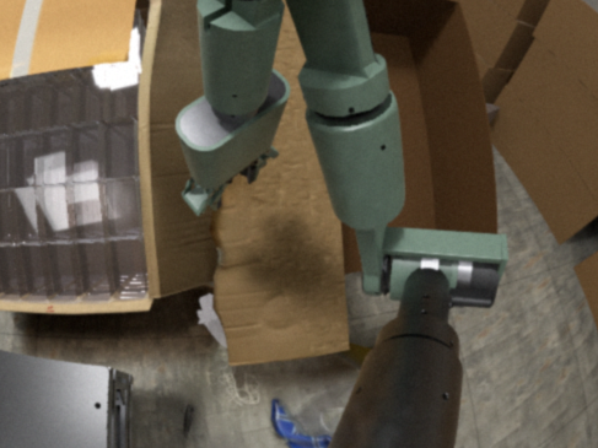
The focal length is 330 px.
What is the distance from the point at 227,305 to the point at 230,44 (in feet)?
1.625

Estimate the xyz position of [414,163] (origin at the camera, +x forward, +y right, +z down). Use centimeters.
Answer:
(95.6, 35.0, -17.6)

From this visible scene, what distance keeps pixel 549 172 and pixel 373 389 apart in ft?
4.937

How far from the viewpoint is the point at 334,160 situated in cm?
21.0

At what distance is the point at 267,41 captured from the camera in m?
0.157

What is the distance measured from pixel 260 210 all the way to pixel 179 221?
0.584ft

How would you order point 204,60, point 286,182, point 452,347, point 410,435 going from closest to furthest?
point 410,435
point 204,60
point 452,347
point 286,182

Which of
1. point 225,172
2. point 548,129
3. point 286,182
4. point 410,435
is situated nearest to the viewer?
point 410,435

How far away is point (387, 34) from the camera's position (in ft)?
2.958

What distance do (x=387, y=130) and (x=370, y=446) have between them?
17.3 cm

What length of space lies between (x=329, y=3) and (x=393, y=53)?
2.992 feet

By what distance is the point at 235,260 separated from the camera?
0.572 m

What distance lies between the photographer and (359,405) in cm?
16.7

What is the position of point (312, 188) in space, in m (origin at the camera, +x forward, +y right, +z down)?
(0.575, 0.024, -0.061)

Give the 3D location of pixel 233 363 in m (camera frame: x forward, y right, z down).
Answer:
(0.614, -0.122, 0.279)

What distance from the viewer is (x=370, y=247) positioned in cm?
28.2

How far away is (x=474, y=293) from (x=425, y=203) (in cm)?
75.4

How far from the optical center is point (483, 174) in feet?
2.541

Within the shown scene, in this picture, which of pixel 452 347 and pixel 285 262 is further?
pixel 285 262

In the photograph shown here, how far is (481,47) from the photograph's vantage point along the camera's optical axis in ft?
4.406

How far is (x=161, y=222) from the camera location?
0.590 meters

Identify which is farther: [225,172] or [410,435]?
[225,172]

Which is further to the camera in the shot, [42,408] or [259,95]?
[42,408]
